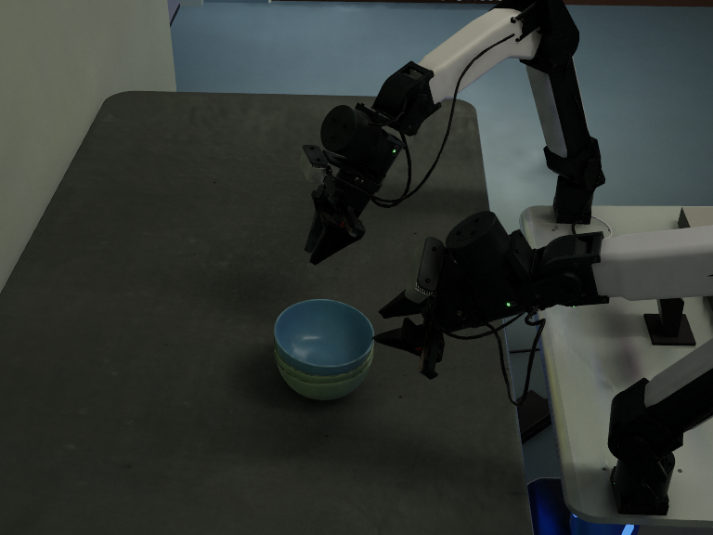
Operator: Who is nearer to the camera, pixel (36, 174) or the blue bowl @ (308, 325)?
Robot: The blue bowl @ (308, 325).
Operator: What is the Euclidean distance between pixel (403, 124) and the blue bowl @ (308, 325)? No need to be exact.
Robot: 0.3 metres.
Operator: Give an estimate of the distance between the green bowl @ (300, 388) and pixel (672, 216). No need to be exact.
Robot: 0.8 metres.
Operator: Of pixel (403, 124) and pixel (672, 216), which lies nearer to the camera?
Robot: Pixel (403, 124).
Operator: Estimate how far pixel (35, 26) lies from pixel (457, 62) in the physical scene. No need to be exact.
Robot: 0.8 metres.
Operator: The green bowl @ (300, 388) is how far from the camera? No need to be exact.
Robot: 1.3 metres.
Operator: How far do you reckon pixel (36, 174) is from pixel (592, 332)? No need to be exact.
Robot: 0.9 metres.
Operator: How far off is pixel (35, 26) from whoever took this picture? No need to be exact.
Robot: 1.6 metres.
